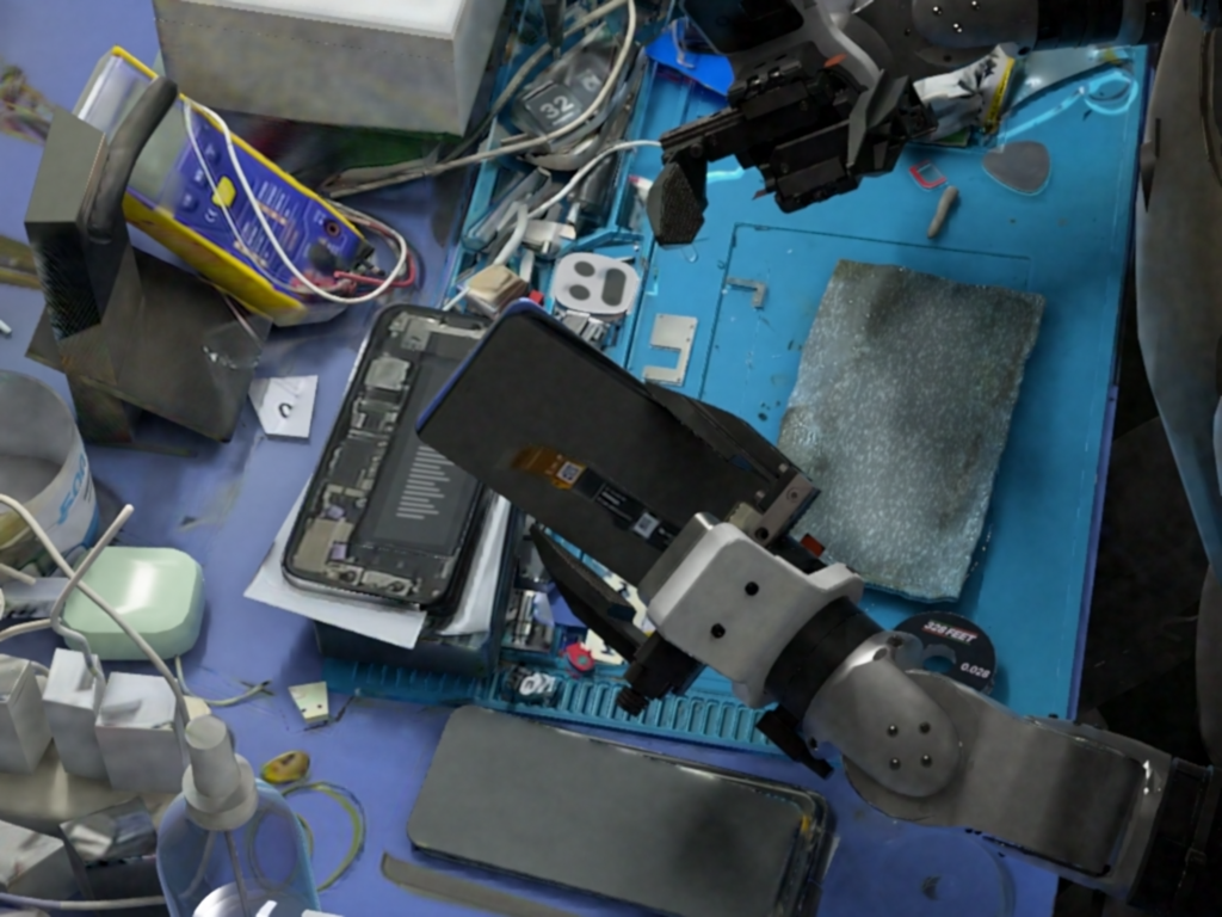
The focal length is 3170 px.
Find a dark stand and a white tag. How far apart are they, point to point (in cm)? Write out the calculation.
Dark stand: pixel (94, 328), depth ≈ 138.4 cm
White tag: pixel (284, 407), depth ≈ 145.7 cm
Gap across the image ≈ 8.2 cm
Depth gap = 145.7 − 138.4 = 7.3 cm
Straight-line distance = √(gap across the image² + depth gap²) = √(8.2² + 7.3²) = 11.0 cm
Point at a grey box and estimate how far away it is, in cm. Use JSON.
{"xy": [276, 73], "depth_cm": 146.7}
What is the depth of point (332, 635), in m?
1.354
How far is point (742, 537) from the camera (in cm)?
115.4
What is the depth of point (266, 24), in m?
1.442
